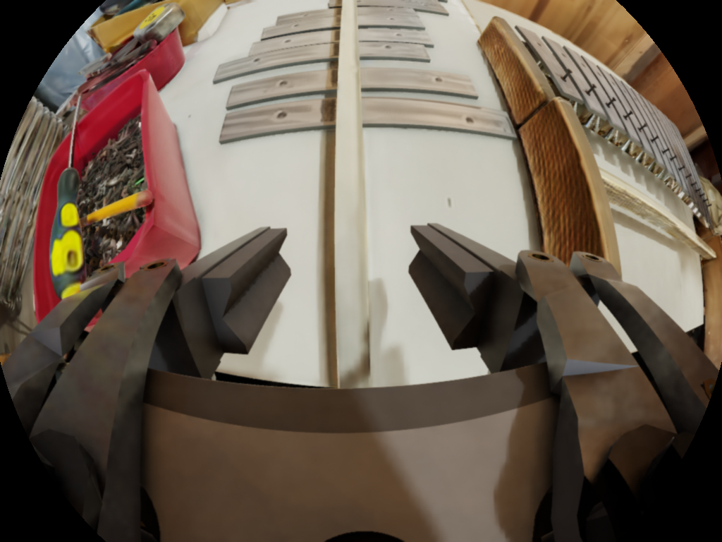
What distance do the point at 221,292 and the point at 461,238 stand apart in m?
0.07

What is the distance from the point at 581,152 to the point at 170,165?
278mm

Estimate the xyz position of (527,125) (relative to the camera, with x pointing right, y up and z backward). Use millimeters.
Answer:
(144, 125, -163)

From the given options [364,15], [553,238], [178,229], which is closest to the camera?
[178,229]

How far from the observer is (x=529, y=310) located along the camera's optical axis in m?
0.04

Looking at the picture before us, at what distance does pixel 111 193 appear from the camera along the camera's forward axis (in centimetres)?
13.3

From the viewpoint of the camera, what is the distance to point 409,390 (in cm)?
2.1

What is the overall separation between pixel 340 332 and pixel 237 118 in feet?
0.64

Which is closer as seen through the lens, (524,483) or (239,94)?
(524,483)

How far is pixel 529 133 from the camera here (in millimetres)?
162

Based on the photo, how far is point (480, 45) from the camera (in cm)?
20.7

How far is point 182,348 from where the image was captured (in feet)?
0.14

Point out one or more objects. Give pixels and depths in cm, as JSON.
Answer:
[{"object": "loose metal bar", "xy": [321, 14], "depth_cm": 20.6}, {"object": "loose pale wood strip", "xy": [349, 62], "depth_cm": 14.0}]

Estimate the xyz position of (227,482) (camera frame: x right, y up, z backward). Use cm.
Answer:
(-0.9, -1.5, -1.2)

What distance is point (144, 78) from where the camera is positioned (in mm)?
108

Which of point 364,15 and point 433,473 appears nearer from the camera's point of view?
point 433,473

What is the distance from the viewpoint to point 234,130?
6.80 inches

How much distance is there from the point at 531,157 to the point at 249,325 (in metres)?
0.23
